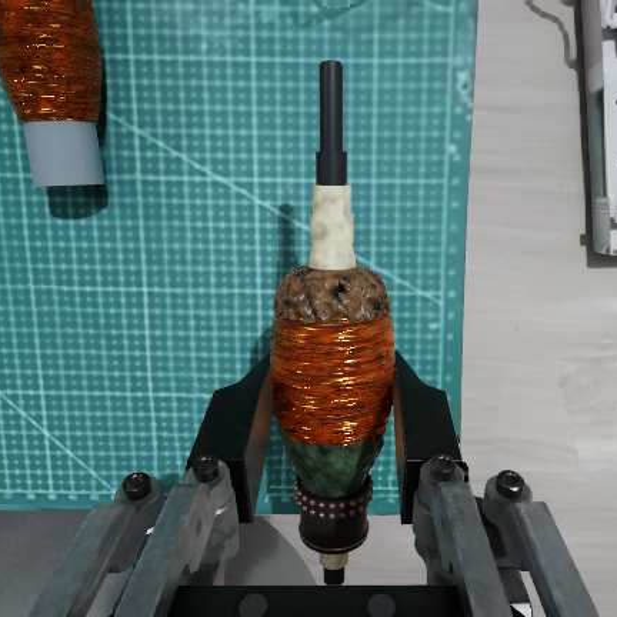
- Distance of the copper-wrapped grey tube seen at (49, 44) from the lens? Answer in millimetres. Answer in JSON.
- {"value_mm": 179}
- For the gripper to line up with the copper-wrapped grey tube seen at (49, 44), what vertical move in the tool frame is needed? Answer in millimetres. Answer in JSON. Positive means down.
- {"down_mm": -92}
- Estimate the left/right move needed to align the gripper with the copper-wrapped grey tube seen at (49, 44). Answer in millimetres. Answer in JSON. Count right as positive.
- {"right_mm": -99}
